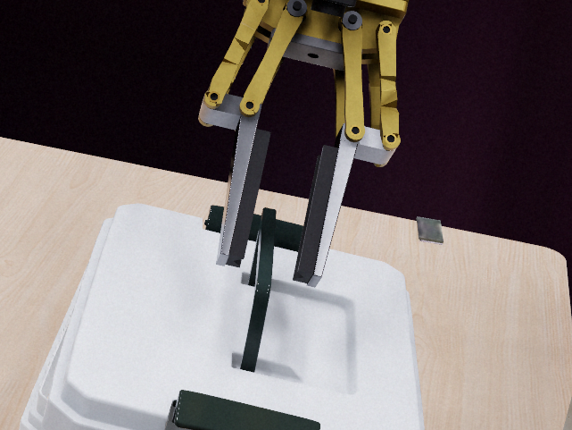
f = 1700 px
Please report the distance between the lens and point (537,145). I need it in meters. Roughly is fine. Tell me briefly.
About 2.3 meters from the camera.
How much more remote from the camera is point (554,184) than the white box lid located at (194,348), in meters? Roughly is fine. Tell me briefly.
Roughly 1.5 meters farther from the camera.
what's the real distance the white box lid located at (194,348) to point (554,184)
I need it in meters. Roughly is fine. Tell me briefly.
Looks like 1.6 meters.
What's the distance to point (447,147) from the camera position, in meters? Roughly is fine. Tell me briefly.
2.4 meters, roughly.
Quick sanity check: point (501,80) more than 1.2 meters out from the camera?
Yes
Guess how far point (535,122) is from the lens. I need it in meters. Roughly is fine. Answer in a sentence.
It's about 2.3 meters away.
